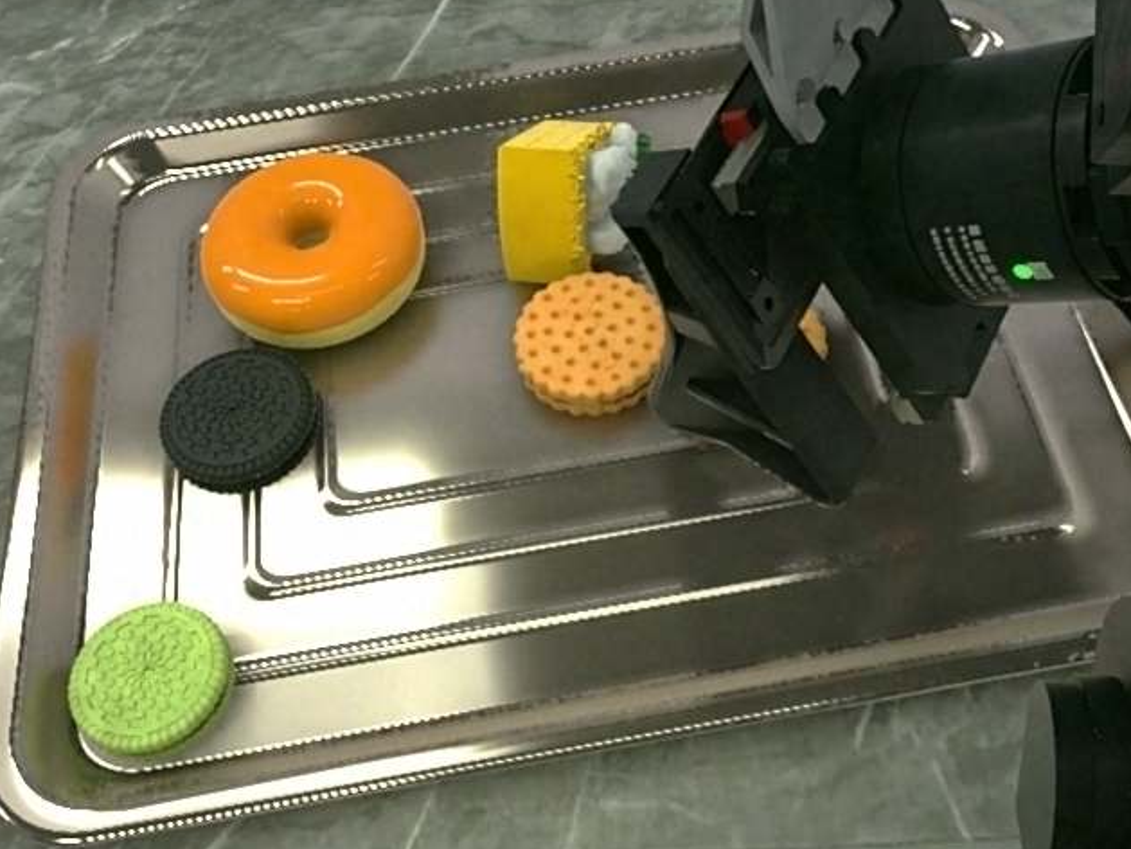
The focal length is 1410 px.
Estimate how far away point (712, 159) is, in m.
0.308
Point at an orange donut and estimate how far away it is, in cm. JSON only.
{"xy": [279, 229], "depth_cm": 44.6}
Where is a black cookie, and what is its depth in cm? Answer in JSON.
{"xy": [247, 403], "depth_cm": 41.9}
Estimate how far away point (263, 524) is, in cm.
40.9
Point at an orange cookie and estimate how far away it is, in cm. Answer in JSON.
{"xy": [583, 348], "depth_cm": 42.7}
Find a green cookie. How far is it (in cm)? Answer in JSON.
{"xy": [168, 646], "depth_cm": 37.4}
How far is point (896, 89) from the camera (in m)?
0.317
